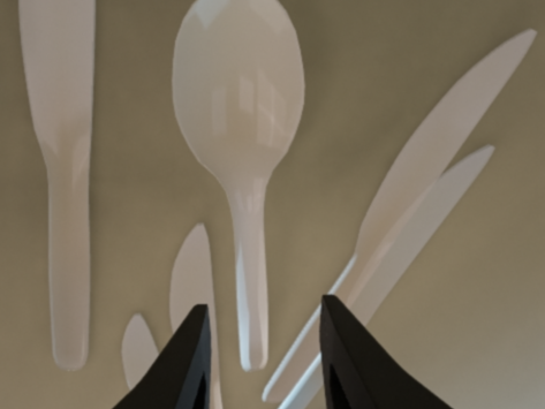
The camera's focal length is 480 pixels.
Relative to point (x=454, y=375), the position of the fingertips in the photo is higher.
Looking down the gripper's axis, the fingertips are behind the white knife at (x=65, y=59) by 0.03 m.
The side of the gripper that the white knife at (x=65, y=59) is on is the left.
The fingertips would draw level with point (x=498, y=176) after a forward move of 0.05 m.
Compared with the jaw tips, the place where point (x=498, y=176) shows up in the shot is higher.
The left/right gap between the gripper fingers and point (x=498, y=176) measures 0.08 m right.
